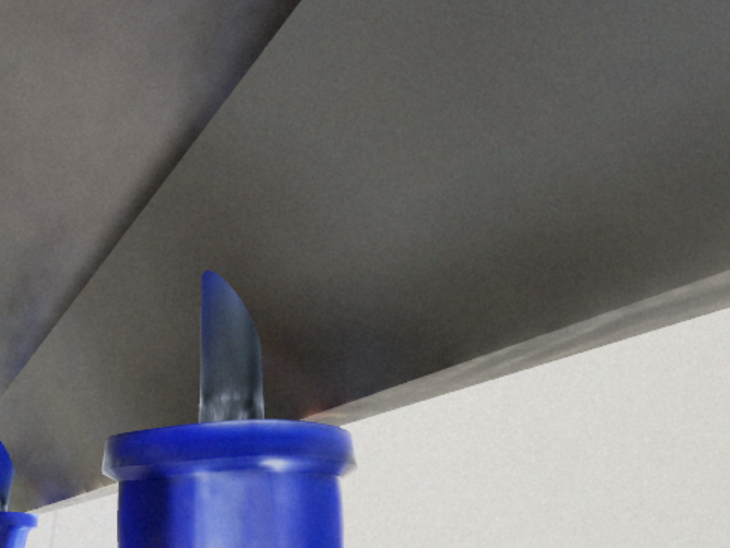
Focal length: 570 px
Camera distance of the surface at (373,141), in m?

It's about 0.087 m away.

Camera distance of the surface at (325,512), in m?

It's about 0.095 m away.

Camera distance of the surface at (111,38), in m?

It's about 0.094 m away.

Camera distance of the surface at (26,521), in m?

It's about 0.264 m away.

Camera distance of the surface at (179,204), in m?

It's about 0.118 m away.

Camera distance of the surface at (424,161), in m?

It's about 0.084 m away.

